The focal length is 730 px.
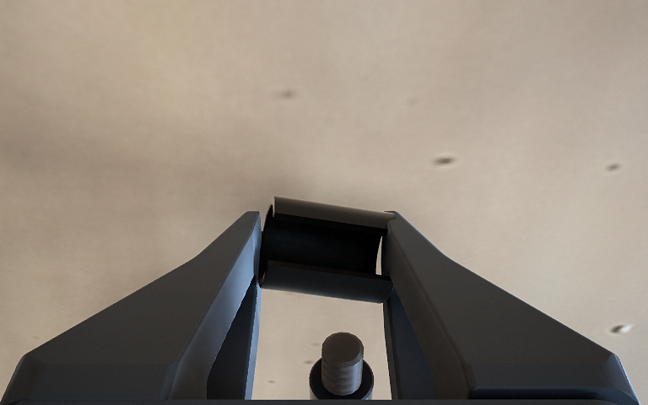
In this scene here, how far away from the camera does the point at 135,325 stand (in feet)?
0.309

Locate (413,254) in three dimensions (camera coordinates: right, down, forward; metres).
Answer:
(0.015, 0.009, 0.124)

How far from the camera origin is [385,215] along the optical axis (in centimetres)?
14.8

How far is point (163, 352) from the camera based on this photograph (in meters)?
0.086

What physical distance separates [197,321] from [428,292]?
0.033m

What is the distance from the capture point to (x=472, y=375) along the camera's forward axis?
0.082 m

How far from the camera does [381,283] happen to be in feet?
0.469

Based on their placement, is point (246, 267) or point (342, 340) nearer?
point (246, 267)

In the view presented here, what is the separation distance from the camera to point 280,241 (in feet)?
0.509

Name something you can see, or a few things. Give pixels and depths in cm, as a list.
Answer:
- small black cable clip (327,244): 15.7 cm

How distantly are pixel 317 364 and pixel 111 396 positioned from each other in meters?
0.096

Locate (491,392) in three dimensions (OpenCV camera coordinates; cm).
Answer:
(1.8, 2.1, 8.1)

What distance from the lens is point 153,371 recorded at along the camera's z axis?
0.270ft

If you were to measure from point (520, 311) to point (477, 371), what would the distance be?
1.9cm

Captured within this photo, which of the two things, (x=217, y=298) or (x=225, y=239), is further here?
(x=225, y=239)

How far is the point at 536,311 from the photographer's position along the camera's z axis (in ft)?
0.324

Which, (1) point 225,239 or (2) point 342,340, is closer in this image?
(1) point 225,239
